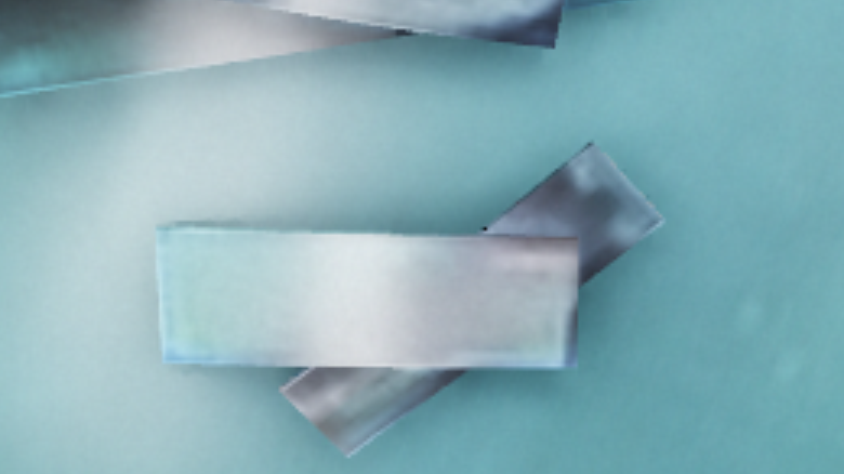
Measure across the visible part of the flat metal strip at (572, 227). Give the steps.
Physical size ≈ 1.4 cm
Edges: (538, 185), (603, 265)
Size in the image = sqrt((603 - 538)^2 + (265 - 185)^2) = 103 px
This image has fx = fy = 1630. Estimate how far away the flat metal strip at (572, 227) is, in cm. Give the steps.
Distance = focal length * physical size / size in the image = 1630 * 1.4 / 103 = 22.2 cm
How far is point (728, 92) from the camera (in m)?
0.22
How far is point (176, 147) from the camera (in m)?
0.22
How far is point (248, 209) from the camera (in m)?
0.22
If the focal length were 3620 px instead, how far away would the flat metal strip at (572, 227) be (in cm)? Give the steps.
Distance = focal length * physical size / size in the image = 3620 * 1.4 / 103 = 49.2 cm
